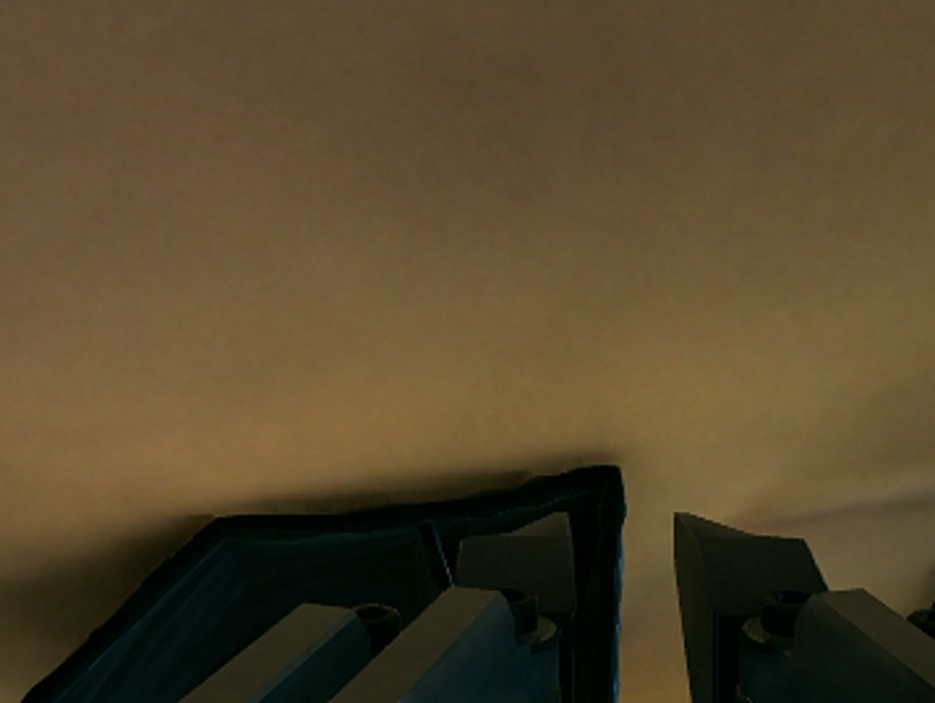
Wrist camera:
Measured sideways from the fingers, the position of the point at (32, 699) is four inches to the left.
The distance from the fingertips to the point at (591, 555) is six inches.
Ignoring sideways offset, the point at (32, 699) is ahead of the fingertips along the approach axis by three inches.
